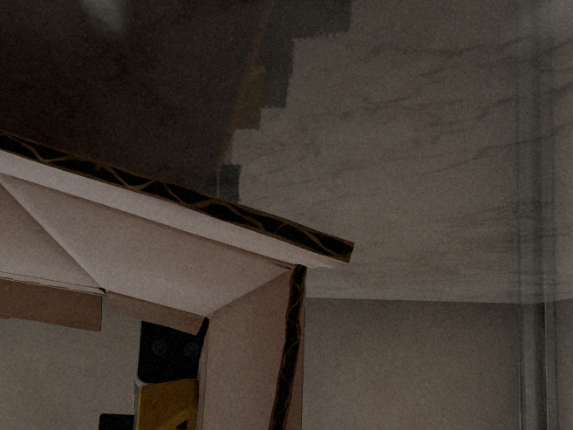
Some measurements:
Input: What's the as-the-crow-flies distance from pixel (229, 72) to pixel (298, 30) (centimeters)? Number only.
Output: 2.4
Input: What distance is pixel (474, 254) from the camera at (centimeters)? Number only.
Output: 42.5
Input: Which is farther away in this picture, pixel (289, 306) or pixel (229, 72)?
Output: pixel (229, 72)
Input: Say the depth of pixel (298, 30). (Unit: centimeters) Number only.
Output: 13.1
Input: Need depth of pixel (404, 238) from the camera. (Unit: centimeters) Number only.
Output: 37.3
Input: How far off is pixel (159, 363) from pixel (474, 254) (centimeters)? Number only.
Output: 19.1
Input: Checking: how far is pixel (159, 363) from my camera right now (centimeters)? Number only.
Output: 51.4
